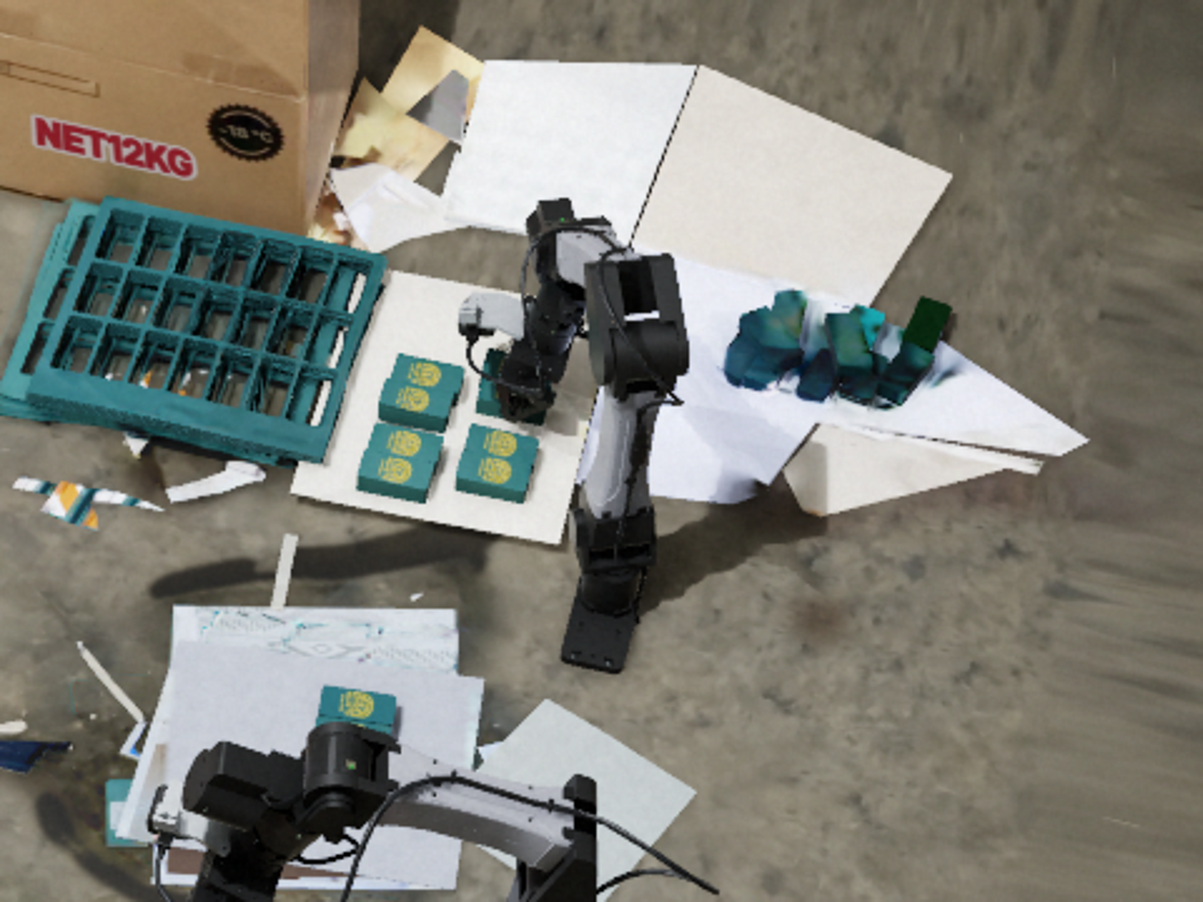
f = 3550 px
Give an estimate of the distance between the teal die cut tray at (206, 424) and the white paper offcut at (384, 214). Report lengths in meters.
I'd say 0.43 m.
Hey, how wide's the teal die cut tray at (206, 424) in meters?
Around 0.34 m, I'd say.
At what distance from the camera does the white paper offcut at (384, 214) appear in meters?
Estimated at 4.21 m.
